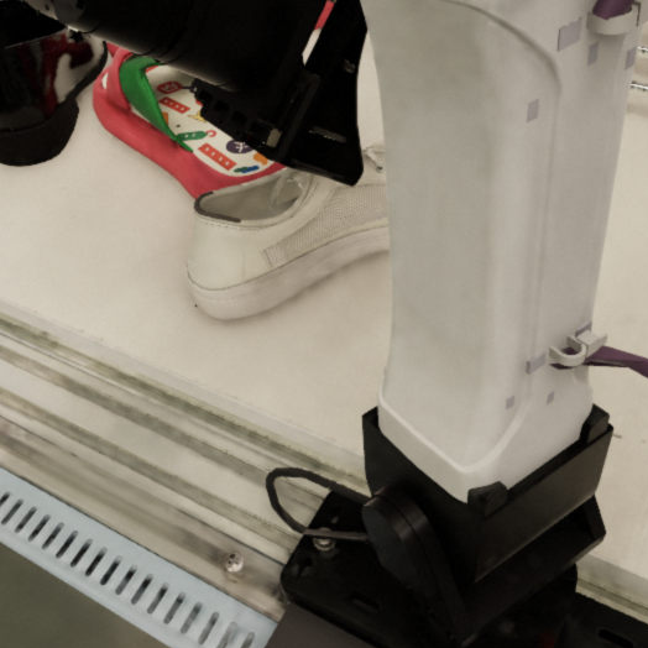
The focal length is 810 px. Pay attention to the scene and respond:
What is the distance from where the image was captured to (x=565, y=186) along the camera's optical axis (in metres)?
0.220

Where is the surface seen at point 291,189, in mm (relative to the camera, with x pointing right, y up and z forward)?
(-28, 104, 632)

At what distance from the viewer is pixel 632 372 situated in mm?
548

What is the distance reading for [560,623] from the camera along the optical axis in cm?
36.2

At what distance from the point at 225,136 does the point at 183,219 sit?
0.261 ft

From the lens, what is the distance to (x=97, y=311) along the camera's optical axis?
0.599 metres

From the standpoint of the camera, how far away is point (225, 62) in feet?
1.382

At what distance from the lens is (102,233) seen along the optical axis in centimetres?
66.0

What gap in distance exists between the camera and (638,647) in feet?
1.335

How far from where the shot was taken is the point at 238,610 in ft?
1.438

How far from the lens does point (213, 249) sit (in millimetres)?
551

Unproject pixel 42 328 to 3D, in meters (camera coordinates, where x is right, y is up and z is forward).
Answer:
(-0.220, -0.003, 0.610)

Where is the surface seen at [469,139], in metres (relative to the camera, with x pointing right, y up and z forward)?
(0.035, 0.046, 0.209)

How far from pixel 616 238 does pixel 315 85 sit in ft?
0.978
